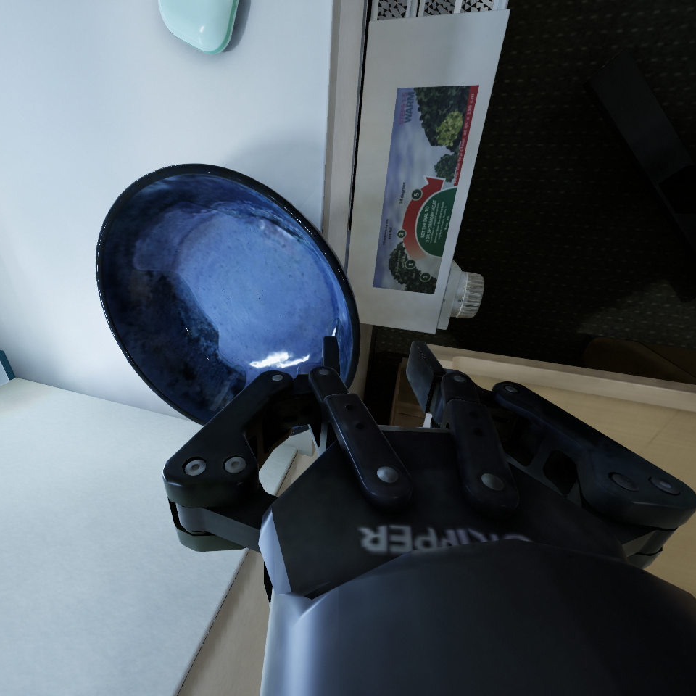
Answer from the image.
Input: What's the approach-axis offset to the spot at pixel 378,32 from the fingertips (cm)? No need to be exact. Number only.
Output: 24
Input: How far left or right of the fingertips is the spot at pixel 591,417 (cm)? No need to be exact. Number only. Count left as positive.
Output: -23
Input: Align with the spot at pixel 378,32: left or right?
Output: right
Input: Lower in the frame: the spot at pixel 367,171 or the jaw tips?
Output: the jaw tips
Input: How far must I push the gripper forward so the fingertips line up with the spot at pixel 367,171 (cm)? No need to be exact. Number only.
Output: 24
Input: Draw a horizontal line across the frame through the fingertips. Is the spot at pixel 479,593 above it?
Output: no
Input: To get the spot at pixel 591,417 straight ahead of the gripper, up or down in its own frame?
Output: down
